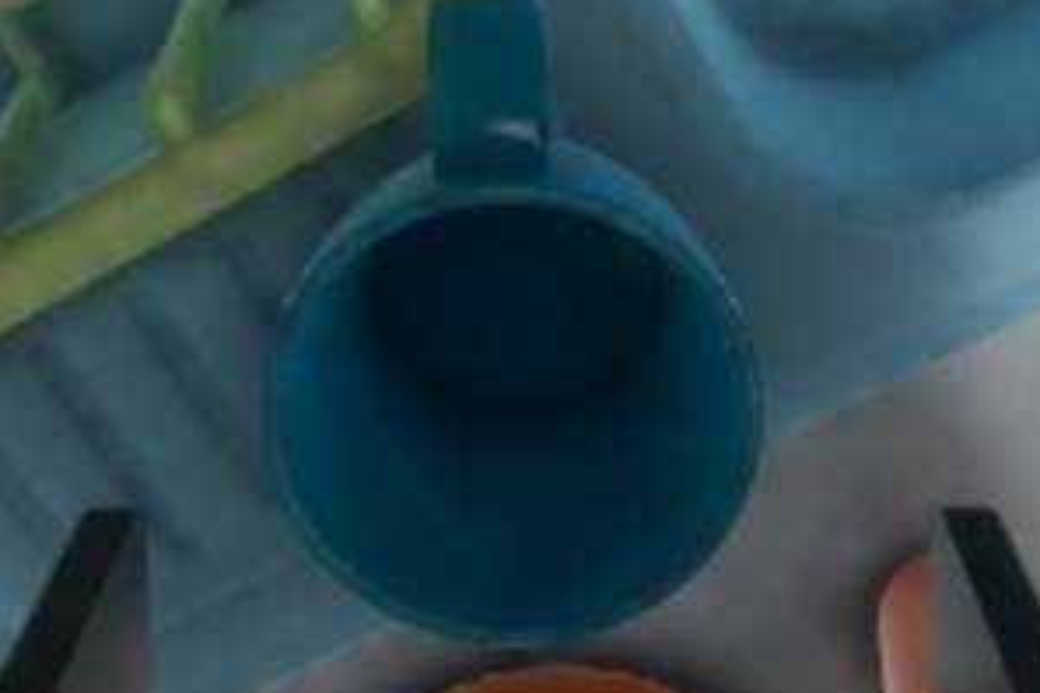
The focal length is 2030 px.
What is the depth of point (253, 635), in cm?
29.3
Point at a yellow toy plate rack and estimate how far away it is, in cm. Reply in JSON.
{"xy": [96, 222], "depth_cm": 26.5}
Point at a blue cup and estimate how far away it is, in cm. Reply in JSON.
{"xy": [432, 449], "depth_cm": 26.8}
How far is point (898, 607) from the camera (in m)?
0.392
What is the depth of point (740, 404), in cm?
23.5
